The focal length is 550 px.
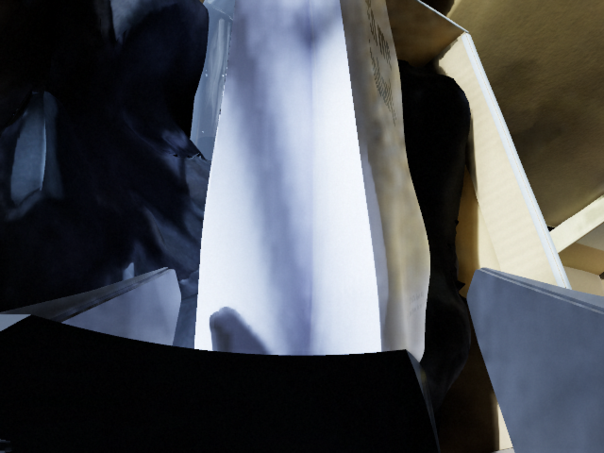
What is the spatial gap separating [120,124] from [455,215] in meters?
0.25

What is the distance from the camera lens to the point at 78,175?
23.5cm

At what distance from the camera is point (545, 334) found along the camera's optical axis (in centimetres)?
9.9

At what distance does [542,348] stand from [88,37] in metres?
0.28

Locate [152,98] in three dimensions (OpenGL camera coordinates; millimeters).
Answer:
(-92, 79, -341)

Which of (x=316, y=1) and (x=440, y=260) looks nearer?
(x=316, y=1)

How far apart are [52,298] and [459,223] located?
0.30m

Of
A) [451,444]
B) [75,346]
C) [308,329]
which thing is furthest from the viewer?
[451,444]

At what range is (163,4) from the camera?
12.12 inches

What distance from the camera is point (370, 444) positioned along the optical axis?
0.072 ft

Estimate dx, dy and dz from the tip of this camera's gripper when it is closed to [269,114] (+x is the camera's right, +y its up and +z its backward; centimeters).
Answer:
(-1.5, 4.6, -2.1)

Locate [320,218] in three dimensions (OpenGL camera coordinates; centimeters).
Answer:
(0.5, 0.2, -16.2)

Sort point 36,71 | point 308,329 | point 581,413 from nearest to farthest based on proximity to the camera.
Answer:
point 581,413 → point 308,329 → point 36,71

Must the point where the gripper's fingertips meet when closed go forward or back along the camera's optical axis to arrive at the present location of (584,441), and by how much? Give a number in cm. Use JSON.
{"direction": "back", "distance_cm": 5.2}

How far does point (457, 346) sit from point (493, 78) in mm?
297

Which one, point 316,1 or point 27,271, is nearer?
point 316,1

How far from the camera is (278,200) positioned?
16.1 cm

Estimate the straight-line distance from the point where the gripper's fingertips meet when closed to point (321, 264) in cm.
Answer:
2.2

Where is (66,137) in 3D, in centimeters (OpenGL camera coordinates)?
(-9.9, 3.8, -23.4)

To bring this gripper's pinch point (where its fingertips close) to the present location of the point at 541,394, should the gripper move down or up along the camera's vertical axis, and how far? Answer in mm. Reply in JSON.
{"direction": "down", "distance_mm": 17}

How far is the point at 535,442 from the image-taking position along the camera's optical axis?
0.344 ft

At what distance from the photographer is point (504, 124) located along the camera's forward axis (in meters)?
0.41

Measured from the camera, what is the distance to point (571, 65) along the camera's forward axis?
53.9 centimetres

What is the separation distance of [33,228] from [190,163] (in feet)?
0.44

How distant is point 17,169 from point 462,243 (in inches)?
12.20

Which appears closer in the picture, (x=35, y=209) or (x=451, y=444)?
(x=35, y=209)

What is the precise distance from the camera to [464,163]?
423 mm
